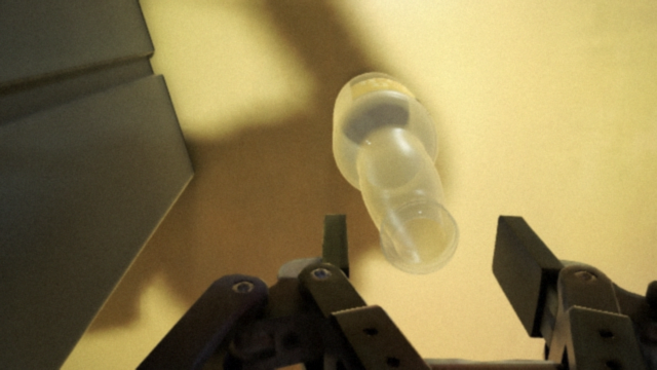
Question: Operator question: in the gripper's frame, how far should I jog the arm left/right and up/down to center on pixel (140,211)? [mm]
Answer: It's 143 millimetres left and 40 millimetres down.

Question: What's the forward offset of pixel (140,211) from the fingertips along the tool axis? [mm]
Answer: Around 114 millimetres forward.

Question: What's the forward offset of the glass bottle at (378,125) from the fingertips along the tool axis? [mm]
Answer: Around 95 millimetres forward.

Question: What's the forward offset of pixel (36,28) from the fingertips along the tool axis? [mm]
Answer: Around 83 millimetres forward.

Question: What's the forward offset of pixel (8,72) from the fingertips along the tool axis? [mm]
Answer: Around 50 millimetres forward.

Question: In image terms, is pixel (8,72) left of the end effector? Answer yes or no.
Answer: Yes

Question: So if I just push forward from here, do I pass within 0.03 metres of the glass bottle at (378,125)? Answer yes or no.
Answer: Yes

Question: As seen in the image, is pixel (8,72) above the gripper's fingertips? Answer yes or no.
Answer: Yes.

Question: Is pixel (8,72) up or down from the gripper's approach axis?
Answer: You'd move up.

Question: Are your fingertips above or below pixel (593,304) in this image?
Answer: The fingertips appear above pixel (593,304) in the image.

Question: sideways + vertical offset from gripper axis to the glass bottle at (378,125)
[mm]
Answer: It's 6 millimetres left and 16 millimetres up.

